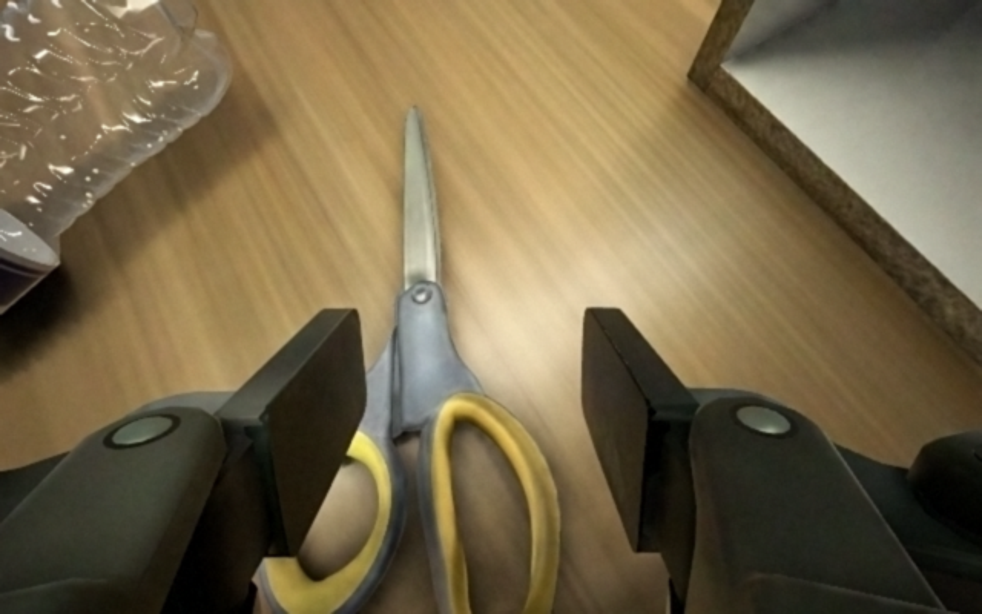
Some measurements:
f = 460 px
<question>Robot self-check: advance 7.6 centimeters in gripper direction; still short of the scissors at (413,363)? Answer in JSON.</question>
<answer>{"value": false}</answer>
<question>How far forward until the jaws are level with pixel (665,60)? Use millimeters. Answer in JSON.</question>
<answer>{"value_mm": 154}</answer>
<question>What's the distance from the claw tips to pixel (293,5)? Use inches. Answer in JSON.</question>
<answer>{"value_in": 9.1}</answer>
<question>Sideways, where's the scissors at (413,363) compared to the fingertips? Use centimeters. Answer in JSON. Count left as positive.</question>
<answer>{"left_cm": 2.2}</answer>
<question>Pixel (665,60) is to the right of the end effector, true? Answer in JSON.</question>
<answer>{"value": true}</answer>
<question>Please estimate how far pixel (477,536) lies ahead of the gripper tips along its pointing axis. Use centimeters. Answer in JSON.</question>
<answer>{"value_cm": 3.1}</answer>
